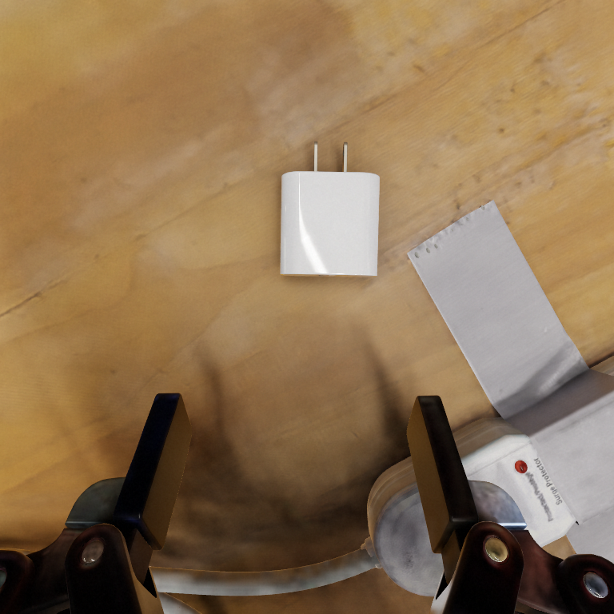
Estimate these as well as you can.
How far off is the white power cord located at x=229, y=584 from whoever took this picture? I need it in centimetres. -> 17.5 centimetres
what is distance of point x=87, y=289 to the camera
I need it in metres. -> 0.192 metres
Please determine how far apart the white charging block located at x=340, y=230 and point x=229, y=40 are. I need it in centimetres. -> 10.8 centimetres
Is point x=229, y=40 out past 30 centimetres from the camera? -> no
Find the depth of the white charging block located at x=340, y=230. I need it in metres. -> 0.163 metres
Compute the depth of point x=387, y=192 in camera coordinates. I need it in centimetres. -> 18.9 centimetres
